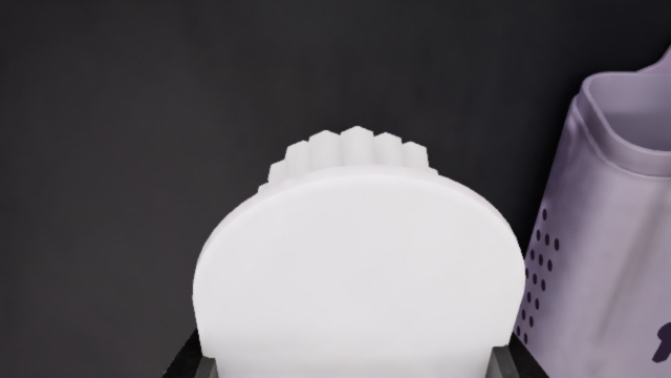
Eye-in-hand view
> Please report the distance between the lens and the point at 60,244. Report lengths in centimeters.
The point at 60,244 has a depth from the camera of 22.6 centimeters.
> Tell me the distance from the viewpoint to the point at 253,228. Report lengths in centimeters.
From the viewpoint of this photo, the point at 253,228 is 8.4 centimeters away.
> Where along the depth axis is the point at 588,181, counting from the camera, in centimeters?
The camera is separated from the point at 588,181 by 17.2 centimeters.
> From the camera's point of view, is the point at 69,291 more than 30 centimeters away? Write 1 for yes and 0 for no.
0
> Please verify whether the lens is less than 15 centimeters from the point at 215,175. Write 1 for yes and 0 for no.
0
